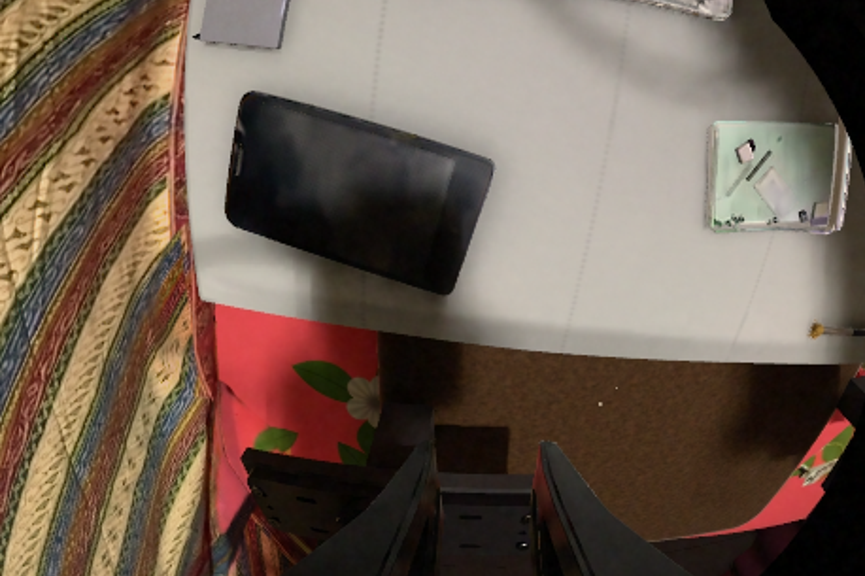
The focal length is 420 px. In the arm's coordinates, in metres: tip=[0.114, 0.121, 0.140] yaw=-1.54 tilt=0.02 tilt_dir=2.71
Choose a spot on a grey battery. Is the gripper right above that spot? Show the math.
Grey battery: pixel (255, 8)
Going straight down, the gripper lands at: (485, 297)
Gap right in the image ≈ -0.095 m
Gap up in the image ≈ 0.131 m
Image right, in the arm's axes = (cos(yaw), sin(yaw)) = (cos(-1.54), sin(-1.54)) = (0.031, -1.000)
Image up, in the arm's axes = (-sin(yaw), cos(yaw)) = (1.000, 0.031)
Move = gap right × image right + gap up × image up = -0.095 × (0.031, -1.000) + 0.131 × (1.000, 0.031) = (0.128, 0.099) m
Goal = tip + move = (0.114, 0.121) + (0.128, 0.099) = (0.242, 0.220) m
Length of the move = √(0.128² + 0.099²) = 0.162 m
Lined up (within 0.02 m)? 0.162 ≥ 0.02, so no
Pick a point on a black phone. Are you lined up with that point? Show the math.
Black phone: pixel (422, 210)
Going straight down, the gripper lands at: (485, 297)
Gap right in the image ≈ -0.025 m
Gap up in the image ≈ 0.043 m
Image right, in the arm's axes = (cos(yaw), sin(yaw)) = (cos(-1.54), sin(-1.54)) = (0.031, -1.000)
Image up, in the arm's axes = (-sin(yaw), cos(yaw)) = (1.000, 0.031)
Move = gap right × image right + gap up × image up = -0.025 × (0.031, -1.000) + 0.043 × (1.000, 0.031) = (0.042, 0.026) m
Goal = tip + move = (0.114, 0.121) + (0.042, 0.026) = (0.156, 0.147) m
Length of the move = √(0.042² + 0.026²) = 0.049 m
Lined up (within 0.02 m)? 0.049 ≥ 0.02, so no
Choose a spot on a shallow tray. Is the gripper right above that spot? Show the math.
Shallow tray: pixel (820, 155)
Going straight down, the gripper lands at: (485, 297)
Gap right in the image ≈ 0.164 m
Gap up in the image ≈ 0.074 m
Image right, in the arm's axes = (cos(yaw), sin(yaw)) = (cos(-1.54), sin(-1.54)) = (0.031, -1.000)
Image up, in the arm's axes = (-sin(yaw), cos(yaw)) = (1.000, 0.031)
Move = gap right × image right + gap up × image up = 0.164 × (0.031, -1.000) + 0.074 × (1.000, 0.031) = (0.079, -0.162) m
Goal = tip + move = (0.114, 0.121) + (0.079, -0.162) = (0.193, -0.041) m
Length of the move = √(0.079² + (-0.162)²) = 0.180 m
Lined up (within 0.02 m)? 0.180 ≥ 0.02, so no
